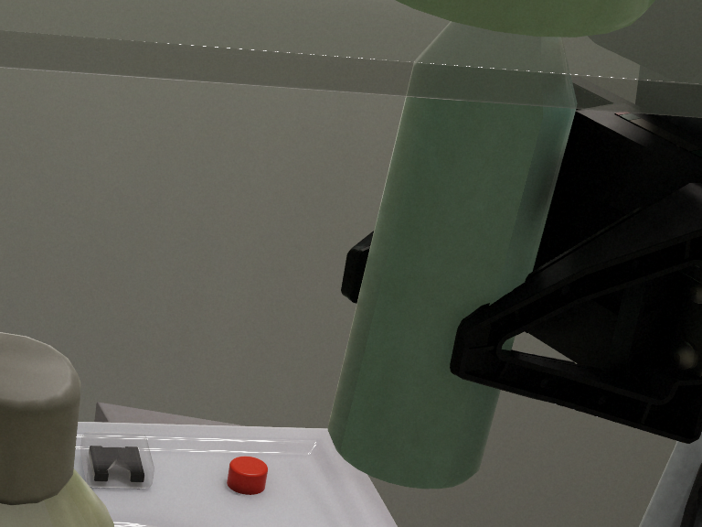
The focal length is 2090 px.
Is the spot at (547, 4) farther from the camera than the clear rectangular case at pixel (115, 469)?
no
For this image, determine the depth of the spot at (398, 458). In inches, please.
20.5 inches
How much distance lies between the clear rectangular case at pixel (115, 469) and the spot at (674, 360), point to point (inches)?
38.9 inches
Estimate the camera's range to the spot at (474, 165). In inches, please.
19.3 inches
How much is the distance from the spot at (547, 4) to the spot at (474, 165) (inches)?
5.4 inches
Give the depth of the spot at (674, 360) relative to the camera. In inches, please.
21.3 inches
